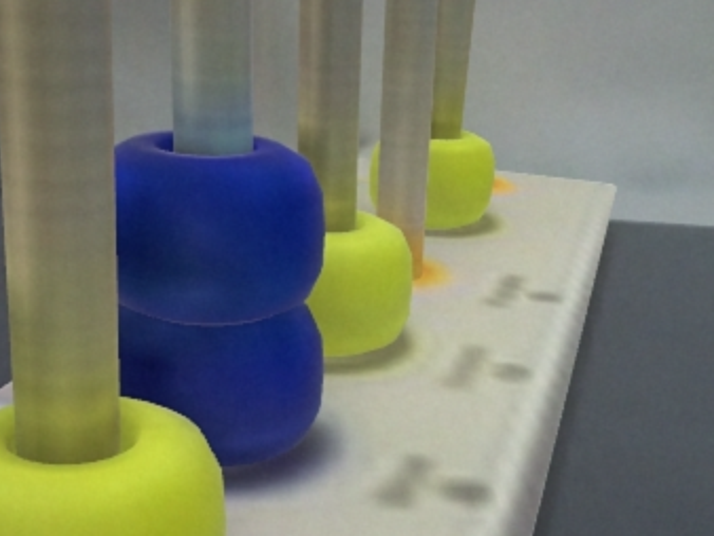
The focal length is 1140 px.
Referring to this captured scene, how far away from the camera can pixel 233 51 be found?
0.13 meters

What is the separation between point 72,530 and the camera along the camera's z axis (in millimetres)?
94

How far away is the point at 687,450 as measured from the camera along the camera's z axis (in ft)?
0.59

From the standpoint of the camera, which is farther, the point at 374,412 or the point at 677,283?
the point at 677,283

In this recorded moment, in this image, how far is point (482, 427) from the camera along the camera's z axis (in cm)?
15.5

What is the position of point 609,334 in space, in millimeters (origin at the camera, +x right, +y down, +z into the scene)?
(51, 13, 228)

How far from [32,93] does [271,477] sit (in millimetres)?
62

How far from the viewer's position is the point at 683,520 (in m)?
0.16

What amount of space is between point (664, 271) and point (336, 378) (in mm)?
131

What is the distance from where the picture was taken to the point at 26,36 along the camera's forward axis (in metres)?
0.09

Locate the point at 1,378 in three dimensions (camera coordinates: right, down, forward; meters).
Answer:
(-0.059, 0.018, 0.192)

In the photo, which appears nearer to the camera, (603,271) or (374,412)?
(374,412)

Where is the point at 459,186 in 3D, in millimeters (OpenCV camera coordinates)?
(22, -17, 241)

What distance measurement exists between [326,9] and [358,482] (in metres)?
0.07

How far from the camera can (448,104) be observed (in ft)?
0.80

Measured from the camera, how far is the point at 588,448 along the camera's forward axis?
17.8cm

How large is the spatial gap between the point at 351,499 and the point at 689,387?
93 millimetres

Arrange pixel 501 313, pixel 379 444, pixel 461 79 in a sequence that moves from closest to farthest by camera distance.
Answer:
1. pixel 379 444
2. pixel 501 313
3. pixel 461 79

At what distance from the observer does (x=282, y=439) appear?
0.14 meters

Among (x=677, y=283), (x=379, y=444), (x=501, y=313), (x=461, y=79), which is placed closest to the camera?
(x=379, y=444)

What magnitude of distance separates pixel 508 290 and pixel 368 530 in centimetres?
9.2

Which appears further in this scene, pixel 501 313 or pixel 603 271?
pixel 603 271
